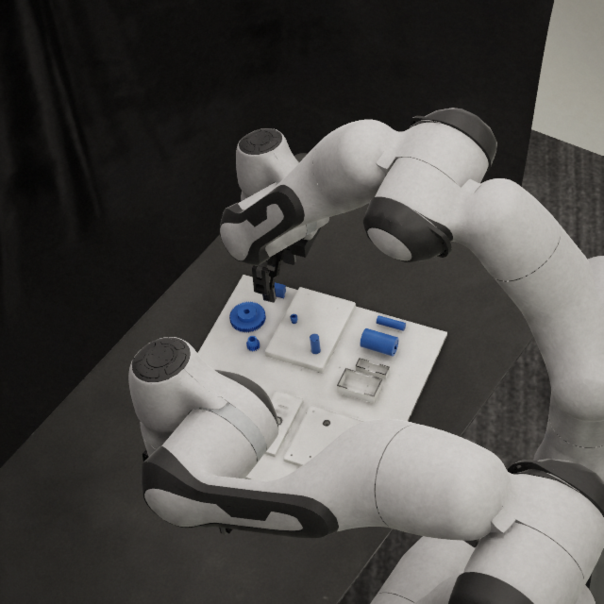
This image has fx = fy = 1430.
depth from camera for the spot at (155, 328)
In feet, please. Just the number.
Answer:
8.1
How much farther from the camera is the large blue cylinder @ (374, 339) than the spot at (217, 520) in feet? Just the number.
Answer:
2.8
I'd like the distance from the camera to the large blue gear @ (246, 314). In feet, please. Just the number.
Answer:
8.0
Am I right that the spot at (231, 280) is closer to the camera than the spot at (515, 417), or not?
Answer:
yes
